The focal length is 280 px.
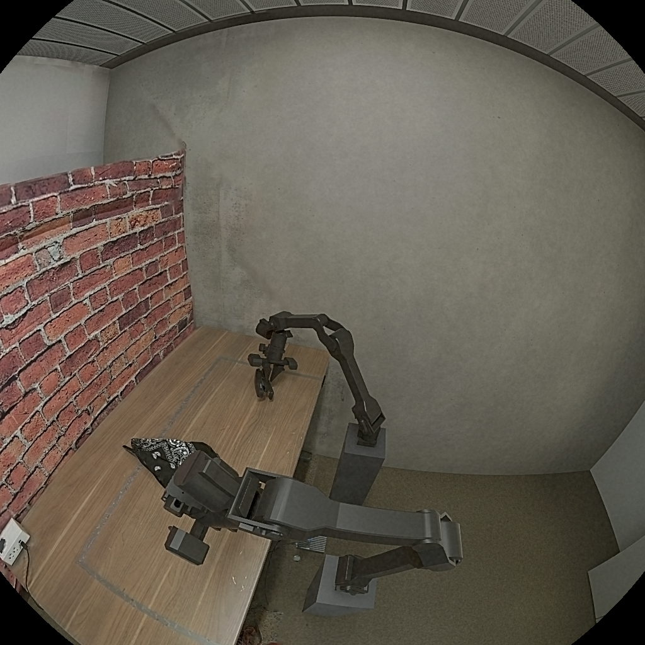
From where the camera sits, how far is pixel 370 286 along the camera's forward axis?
3.912ft

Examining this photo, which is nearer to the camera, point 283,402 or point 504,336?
point 283,402

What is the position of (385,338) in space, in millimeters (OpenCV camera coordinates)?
(293, 75, 1290)

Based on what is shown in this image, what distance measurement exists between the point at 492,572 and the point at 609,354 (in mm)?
1470

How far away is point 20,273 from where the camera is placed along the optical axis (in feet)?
1.367

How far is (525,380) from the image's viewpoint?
123.5cm

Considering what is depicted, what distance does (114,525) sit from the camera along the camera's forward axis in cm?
48.1

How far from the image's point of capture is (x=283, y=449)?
2.782 ft

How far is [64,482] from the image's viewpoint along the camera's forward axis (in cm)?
52.0

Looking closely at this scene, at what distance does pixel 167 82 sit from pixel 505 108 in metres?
1.536

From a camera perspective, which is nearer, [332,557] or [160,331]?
[332,557]

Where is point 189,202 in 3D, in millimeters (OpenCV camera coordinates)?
(-640, -577, 1160)

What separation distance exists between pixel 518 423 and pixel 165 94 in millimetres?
2696

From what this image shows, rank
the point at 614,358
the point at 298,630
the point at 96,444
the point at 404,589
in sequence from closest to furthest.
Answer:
the point at 96,444 → the point at 298,630 → the point at 404,589 → the point at 614,358

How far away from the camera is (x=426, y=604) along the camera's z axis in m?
0.862

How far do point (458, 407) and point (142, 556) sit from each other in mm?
1560

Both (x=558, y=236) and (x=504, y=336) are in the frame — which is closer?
(x=558, y=236)

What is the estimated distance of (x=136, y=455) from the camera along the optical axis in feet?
2.223

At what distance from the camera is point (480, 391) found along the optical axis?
132.0cm

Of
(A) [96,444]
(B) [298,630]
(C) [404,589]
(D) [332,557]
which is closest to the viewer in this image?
(D) [332,557]

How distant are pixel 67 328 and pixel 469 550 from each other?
2211 millimetres

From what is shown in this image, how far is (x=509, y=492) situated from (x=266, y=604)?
1.750 meters

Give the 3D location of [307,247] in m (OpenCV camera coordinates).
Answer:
(-0.066, -0.318, 1.167)
